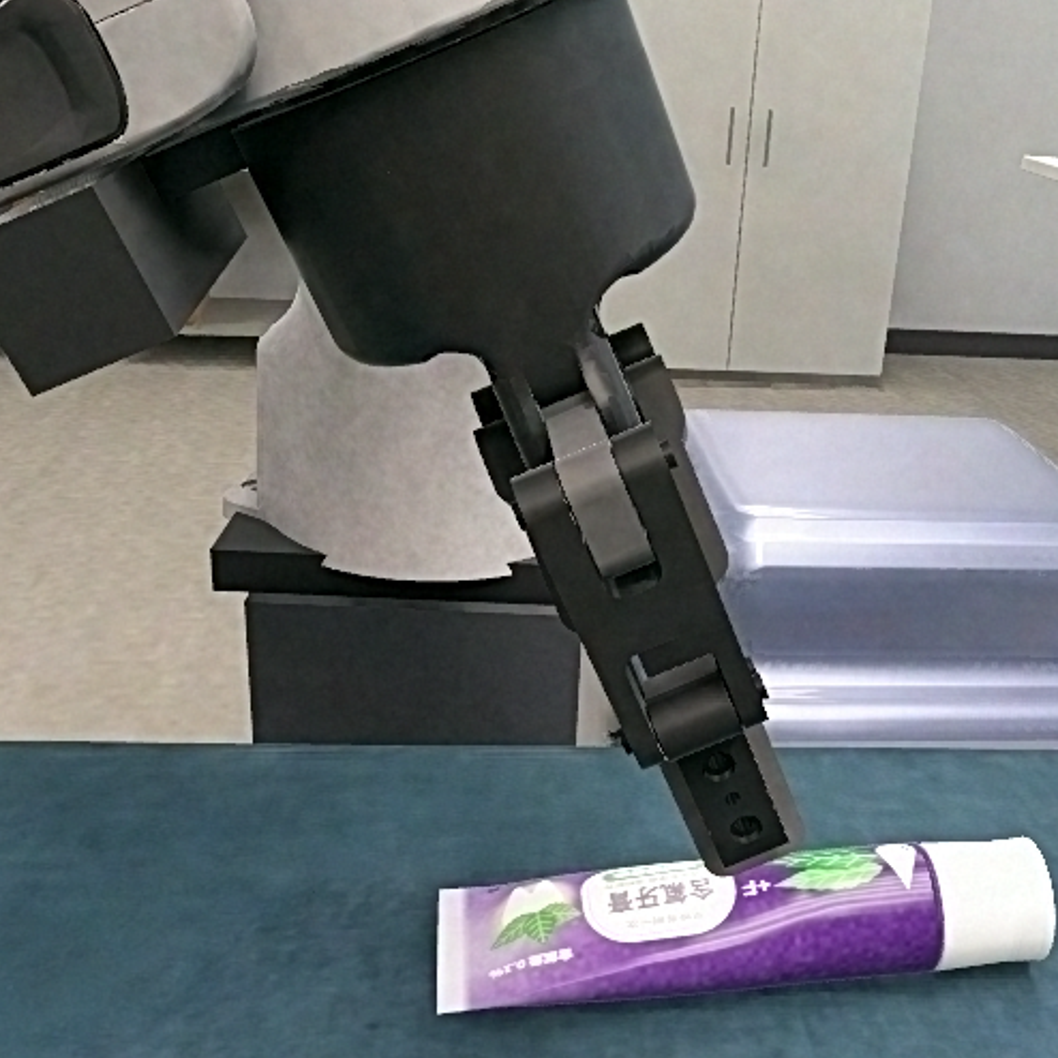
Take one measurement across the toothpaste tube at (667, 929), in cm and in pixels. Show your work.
Actual size ≈ 13.2 cm
Opposite edges: (437, 950), (942, 905)
Apparent size = √((942 − 437)² + (950 − 905)²) = 507 px
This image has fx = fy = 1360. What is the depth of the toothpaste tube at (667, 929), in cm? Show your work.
Depth = focal length × actual size ÷ apparent size = 1360 × 13.2 ÷ 507 = 35.4 cm
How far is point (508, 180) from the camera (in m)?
0.221
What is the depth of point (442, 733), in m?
0.592
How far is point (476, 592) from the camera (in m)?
0.576
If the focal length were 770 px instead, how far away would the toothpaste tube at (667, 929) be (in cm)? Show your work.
Depth = focal length × actual size ÷ apparent size = 770 × 13.2 ÷ 507 = 20.0 cm
